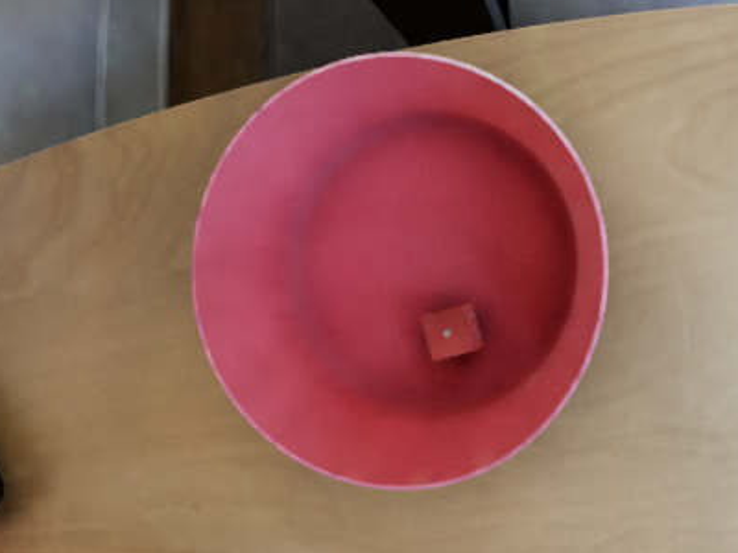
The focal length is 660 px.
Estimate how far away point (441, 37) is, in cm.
65.7
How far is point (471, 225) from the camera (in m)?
0.212
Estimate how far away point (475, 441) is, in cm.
18.4
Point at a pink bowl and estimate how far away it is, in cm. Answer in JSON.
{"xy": [336, 172], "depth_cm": 22.2}
